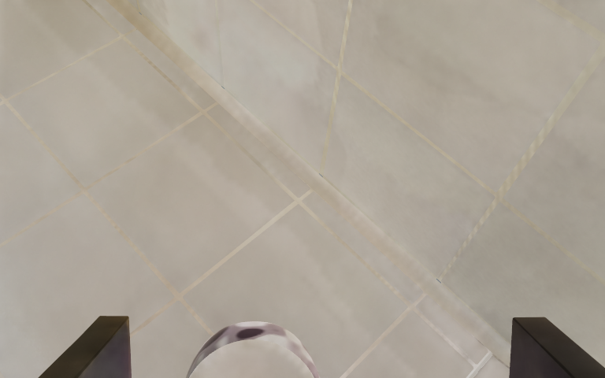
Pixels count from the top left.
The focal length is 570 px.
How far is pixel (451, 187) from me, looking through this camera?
0.32 meters
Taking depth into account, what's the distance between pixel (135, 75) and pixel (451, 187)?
0.29 meters
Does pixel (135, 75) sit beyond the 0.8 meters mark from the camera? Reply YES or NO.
NO
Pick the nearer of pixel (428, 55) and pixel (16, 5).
Pixel (428, 55)
